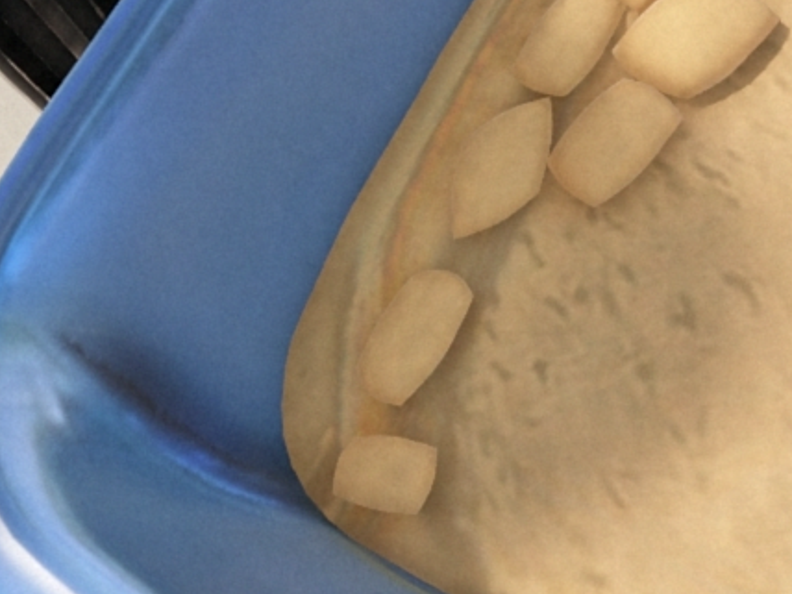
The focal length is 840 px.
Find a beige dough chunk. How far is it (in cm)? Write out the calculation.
Location: (557, 58)
Edges: (540, 20), (598, 58)
Span in pixels = sqrt((598 - 540)^2 + (58 - 20)^2) = 69 px
Physical span ≈ 1.9 cm
Distance from the camera = focal length * physical span / span in pixels = 840 * 1.9 / 69 = 23.1 cm
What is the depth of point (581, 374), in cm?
20.7
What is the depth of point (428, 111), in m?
0.230
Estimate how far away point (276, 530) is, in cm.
18.3
